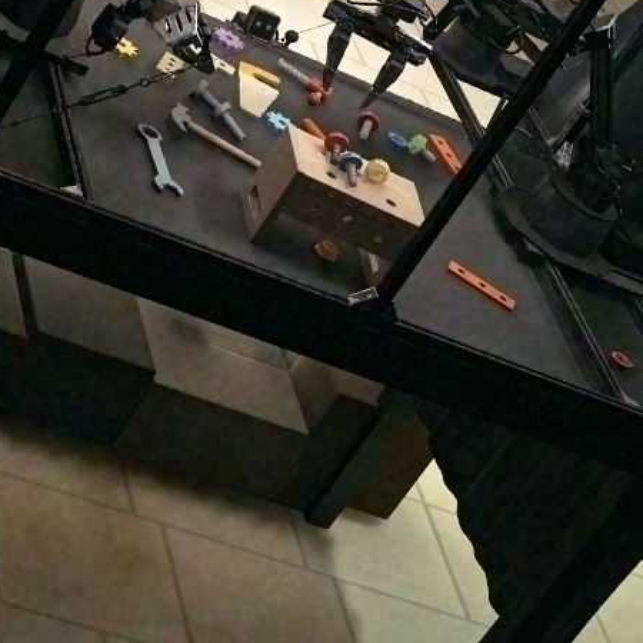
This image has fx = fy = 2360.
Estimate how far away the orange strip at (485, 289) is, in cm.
337.1
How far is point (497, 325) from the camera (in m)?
3.34
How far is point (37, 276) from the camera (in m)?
3.99
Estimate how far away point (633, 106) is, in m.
3.85
